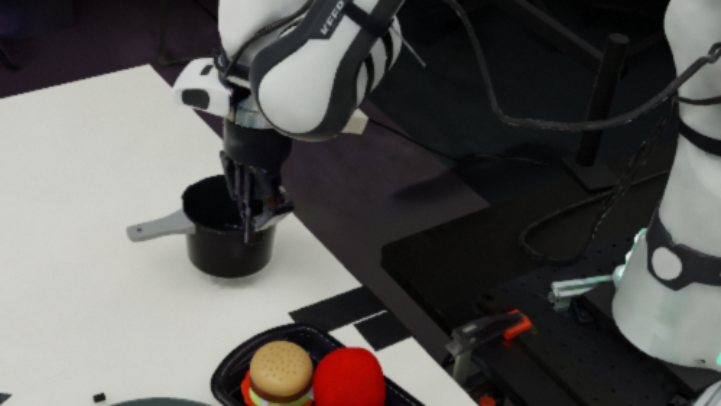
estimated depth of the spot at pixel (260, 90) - 88 centimeters.
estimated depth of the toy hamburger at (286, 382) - 101 centimeters.
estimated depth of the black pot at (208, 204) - 124 centimeters.
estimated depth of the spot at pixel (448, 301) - 119 centimeters.
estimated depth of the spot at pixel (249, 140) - 103 centimeters.
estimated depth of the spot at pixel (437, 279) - 122 centimeters.
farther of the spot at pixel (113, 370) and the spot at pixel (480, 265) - The spot at pixel (480, 265).
